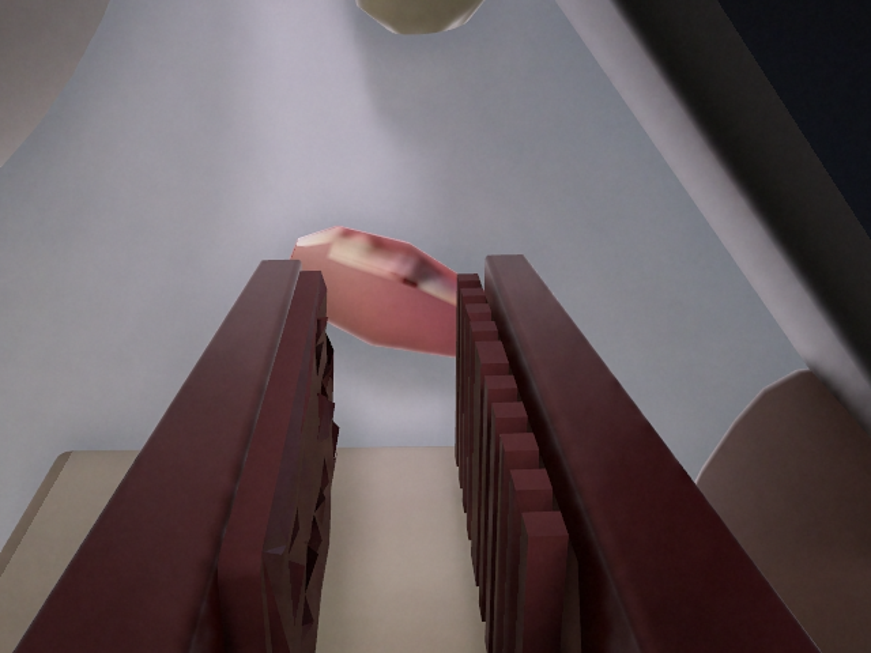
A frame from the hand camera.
Question: Work out how far left or right the spot at pixel 430,4 is from the claw. I need it in mm.
Answer: right 4 mm

Question: If the gripper moves 20 mm in the direction it points, is it still short of the spot at pixel 430,4, or not?
A. Yes B. No
Answer: B.

Question: what move, relative to the hand itself, reaches the spot at pixel 402,2
A. right 1 mm, down 34 mm, forward 8 mm B. right 1 mm, up 34 mm, forward 8 mm
Answer: B.

